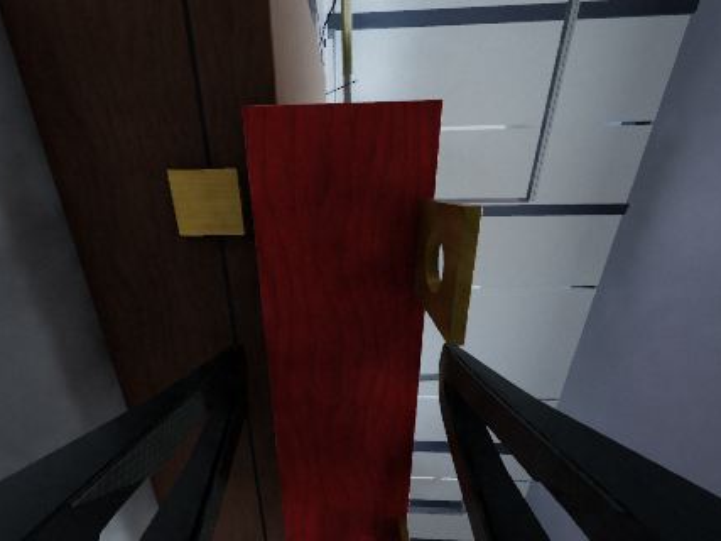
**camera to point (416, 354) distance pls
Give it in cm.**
8cm

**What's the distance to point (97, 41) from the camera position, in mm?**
82mm

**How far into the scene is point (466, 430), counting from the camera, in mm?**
84mm

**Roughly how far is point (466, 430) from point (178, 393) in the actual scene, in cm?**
8cm

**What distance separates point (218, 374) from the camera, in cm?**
7cm

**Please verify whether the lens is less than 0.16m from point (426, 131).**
Yes

